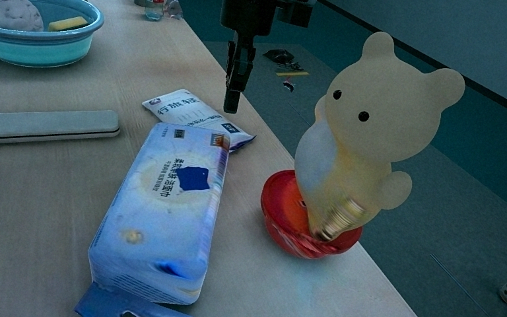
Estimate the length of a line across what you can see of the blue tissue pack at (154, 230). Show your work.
True size ≈ 20.2 cm
Edge pixels: (134, 314), (181, 124)
Apparent size = √((181 − 134)² + (314 − 124)²) = 196 px
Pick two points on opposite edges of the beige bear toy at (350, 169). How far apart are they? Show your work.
True size ≈ 18.3 cm
Edge pixels: (314, 238), (408, 64)
Apparent size = √((408 − 314)² + (238 − 64)²) = 198 px
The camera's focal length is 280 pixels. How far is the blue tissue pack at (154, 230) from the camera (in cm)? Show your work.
Depth = focal length × true size ÷ apparent size = 280 × 20.2 ÷ 196 = 28.9 cm
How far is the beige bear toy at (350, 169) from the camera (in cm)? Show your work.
Depth = focal length × true size ÷ apparent size = 280 × 18.3 ÷ 198 = 25.9 cm
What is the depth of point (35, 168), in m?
0.354
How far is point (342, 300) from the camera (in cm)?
31.7
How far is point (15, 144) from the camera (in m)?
0.374
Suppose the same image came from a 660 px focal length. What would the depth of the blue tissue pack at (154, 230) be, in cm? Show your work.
Depth = focal length × true size ÷ apparent size = 660 × 20.2 ÷ 196 = 68.0 cm
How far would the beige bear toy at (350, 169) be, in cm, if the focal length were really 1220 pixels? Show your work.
Depth = focal length × true size ÷ apparent size = 1220 × 18.3 ÷ 198 = 112.8 cm
